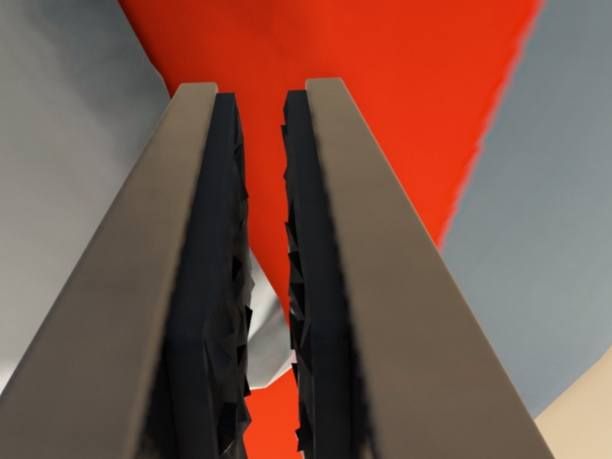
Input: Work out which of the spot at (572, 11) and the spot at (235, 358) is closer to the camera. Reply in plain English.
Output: Between the spot at (572, 11) and the spot at (235, 358), the lens is nearest to the spot at (235, 358).
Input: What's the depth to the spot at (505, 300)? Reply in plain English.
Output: The camera is separated from the spot at (505, 300) by 139 millimeters.
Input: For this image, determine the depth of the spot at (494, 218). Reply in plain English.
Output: The spot at (494, 218) is at a depth of 126 millimeters.
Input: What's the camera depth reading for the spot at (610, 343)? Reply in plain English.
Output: The distance between the lens and the spot at (610, 343) is 146 millimeters.
